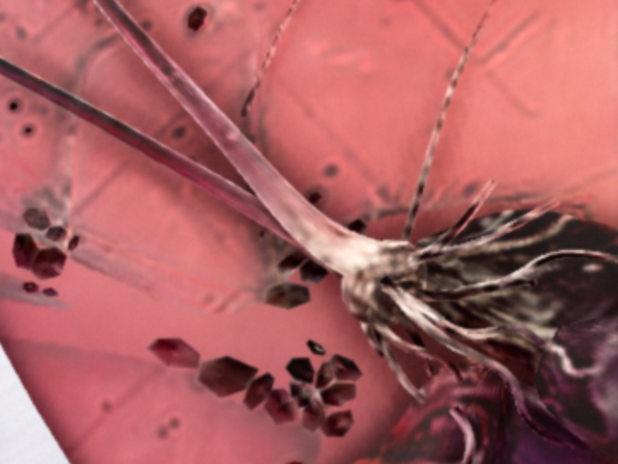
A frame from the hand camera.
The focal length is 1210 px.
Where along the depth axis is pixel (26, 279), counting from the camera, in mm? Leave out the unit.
341

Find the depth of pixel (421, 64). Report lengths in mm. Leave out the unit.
339

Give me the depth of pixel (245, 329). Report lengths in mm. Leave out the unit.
335

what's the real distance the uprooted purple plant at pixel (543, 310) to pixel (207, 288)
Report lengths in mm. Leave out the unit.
92

